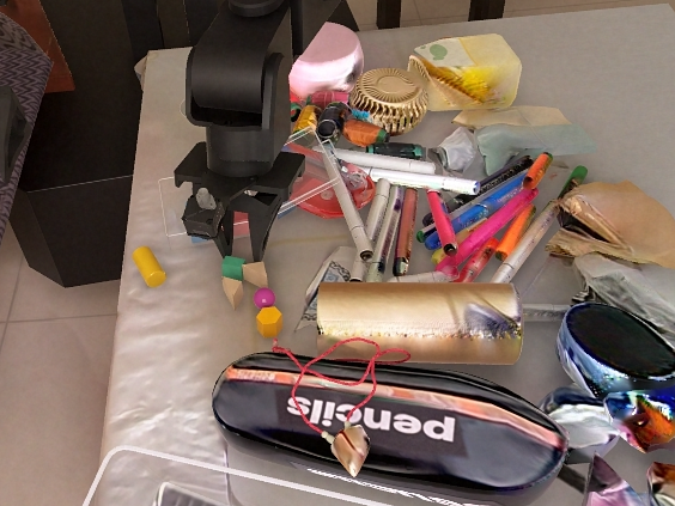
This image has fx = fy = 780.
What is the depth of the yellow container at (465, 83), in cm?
84.6
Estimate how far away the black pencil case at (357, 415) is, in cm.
54.6
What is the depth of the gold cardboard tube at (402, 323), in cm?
59.4
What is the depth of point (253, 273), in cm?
70.8
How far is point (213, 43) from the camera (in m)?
0.606
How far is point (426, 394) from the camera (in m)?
0.556
